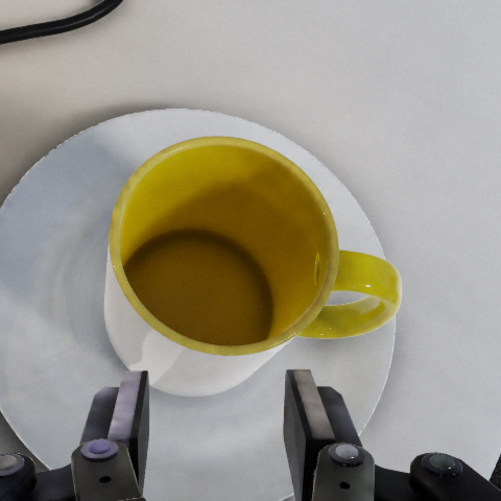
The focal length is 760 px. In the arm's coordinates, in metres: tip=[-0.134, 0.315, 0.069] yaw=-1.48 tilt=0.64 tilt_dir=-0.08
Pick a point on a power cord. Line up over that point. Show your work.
Power cord: pixel (44, 29)
Where the gripper would land: (169, 442)
Gap right in the picture ≈ -0.066 m
Gap up in the picture ≈ 0.205 m
Picture right, in the arm's axes = (cos(yaw), sin(yaw)) = (cos(-1.48), sin(-1.48)) = (0.091, -0.996)
Picture up, in the arm's axes = (-sin(yaw), cos(yaw)) = (0.996, 0.091)
Move = gap right × picture right + gap up × picture up = -0.066 × (0.091, -0.996) + 0.205 × (0.996, 0.091) = (0.198, 0.084) m
New position = tip + move = (-0.134, 0.315) + (0.198, 0.084) = (0.064, 0.399) m
Length of the move = √(0.198² + 0.084²) = 0.215 m
Lined up before the move (within 0.02 m)? 0.215 ≥ 0.02, so no
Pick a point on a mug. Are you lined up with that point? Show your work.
Mug: pixel (235, 295)
Where the gripper would land: (169, 442)
Gap right in the picture ≈ 0.030 m
Gap up in the picture ≈ 0.067 m
Picture right, in the arm's axes = (cos(yaw), sin(yaw)) = (cos(-1.48), sin(-1.48)) = (0.091, -0.996)
Picture up, in the arm's axes = (-sin(yaw), cos(yaw)) = (0.996, 0.091)
Move = gap right × picture right + gap up × picture up = 0.030 × (0.091, -0.996) + 0.067 × (0.996, 0.091) = (0.069, -0.024) m
New position = tip + move = (-0.134, 0.315) + (0.069, -0.024) = (-0.065, 0.291) m
Length of the move = √(0.069² + (-0.024)²) = 0.073 m
Lined up (within 0.02 m)? 0.073 ≥ 0.02, so no
